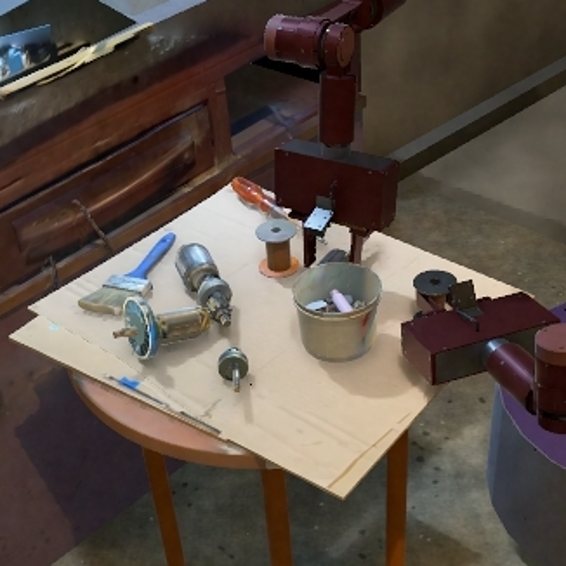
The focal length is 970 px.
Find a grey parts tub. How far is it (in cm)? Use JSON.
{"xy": [349, 341], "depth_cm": 120.7}
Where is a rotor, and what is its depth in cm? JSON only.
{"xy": [174, 323], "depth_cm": 127.0}
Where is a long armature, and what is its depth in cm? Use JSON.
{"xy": [198, 264], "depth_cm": 135.5}
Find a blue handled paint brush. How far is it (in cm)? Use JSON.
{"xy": [101, 301], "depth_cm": 137.4}
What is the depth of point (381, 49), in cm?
265.4
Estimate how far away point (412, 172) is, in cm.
289.5
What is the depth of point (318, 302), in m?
1.269
